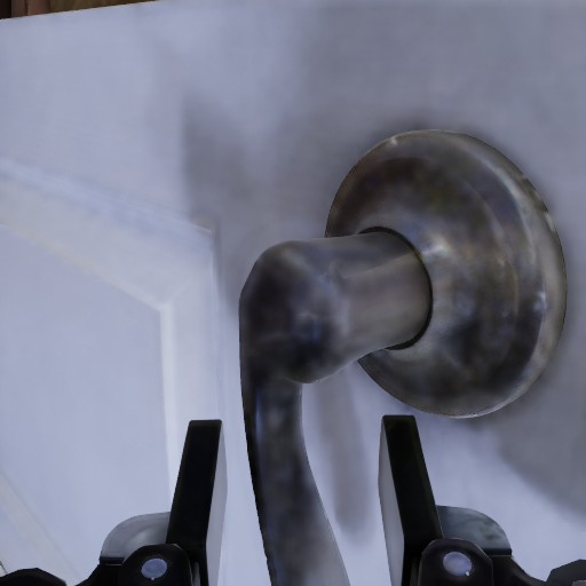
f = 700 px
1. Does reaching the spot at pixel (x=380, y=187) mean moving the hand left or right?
right
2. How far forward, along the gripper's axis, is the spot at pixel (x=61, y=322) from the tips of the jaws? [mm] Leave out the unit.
204
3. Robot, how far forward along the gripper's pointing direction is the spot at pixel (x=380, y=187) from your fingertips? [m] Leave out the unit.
0.027
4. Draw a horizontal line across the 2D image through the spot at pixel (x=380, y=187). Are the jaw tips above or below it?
Below
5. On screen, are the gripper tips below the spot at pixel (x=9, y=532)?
No
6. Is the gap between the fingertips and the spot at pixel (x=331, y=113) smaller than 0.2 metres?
Yes
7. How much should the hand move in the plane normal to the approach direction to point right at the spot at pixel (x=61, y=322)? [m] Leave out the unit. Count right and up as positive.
-0.127, -0.081
